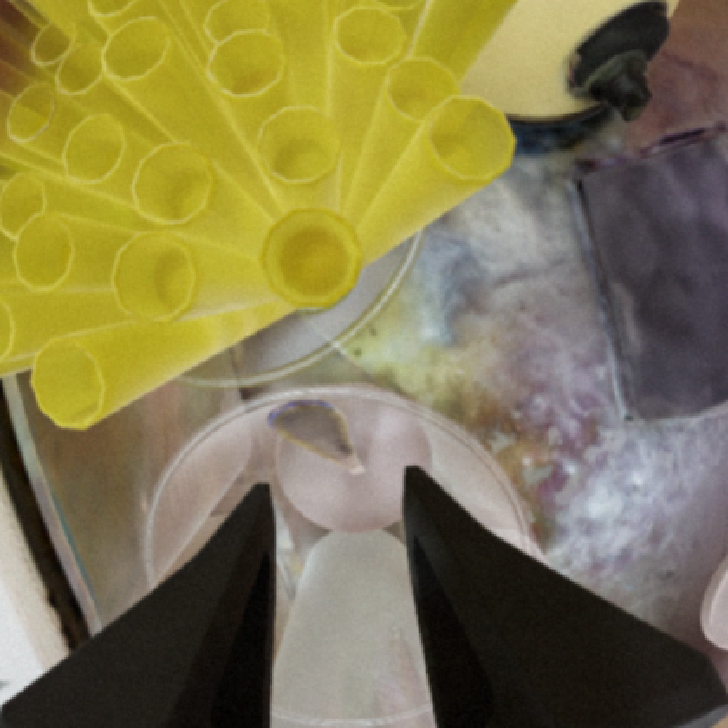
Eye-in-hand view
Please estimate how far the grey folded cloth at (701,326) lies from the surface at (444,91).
0.263 metres
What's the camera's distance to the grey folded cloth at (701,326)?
0.246 metres
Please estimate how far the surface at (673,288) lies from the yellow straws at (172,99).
0.273 metres
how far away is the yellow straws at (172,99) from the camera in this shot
0.053 metres
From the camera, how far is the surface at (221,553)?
0.075 metres
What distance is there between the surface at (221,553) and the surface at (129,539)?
0.056 metres
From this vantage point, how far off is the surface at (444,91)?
0.055 metres
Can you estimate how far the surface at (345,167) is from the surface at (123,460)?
0.093 metres
